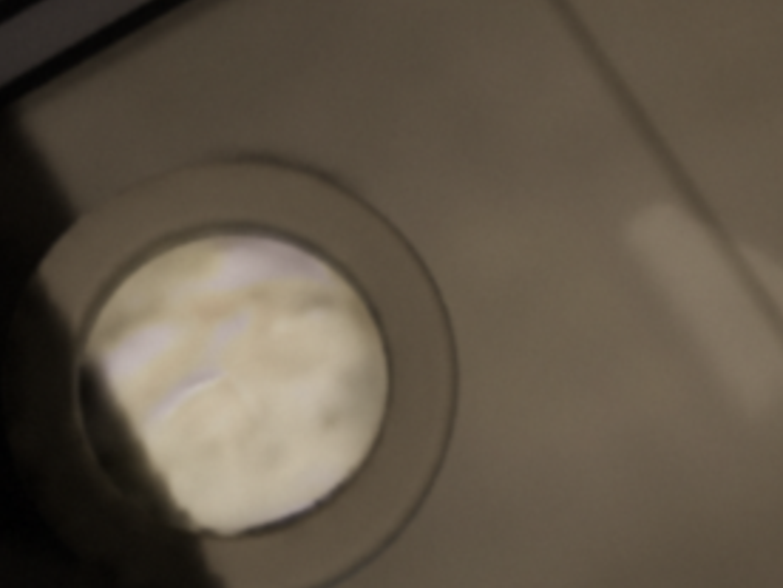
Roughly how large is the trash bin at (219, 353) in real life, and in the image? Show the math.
Actual size: about 18.7 cm
Edge pixels: (129, 587), (332, 181)
Size in the image = sqrt((332 - 129)^2 + (587 - 181)^2) = 454 px
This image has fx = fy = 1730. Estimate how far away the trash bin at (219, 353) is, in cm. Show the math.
Depth = focal length * actual size / size in the image = 1730 * 18.7 / 454 = 71.3 cm
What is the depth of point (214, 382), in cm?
70.8
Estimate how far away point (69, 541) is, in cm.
69.5
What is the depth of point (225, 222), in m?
0.729
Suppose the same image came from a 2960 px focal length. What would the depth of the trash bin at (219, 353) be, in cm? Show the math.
Depth = focal length * actual size / size in the image = 2960 * 18.7 / 454 = 121.9 cm
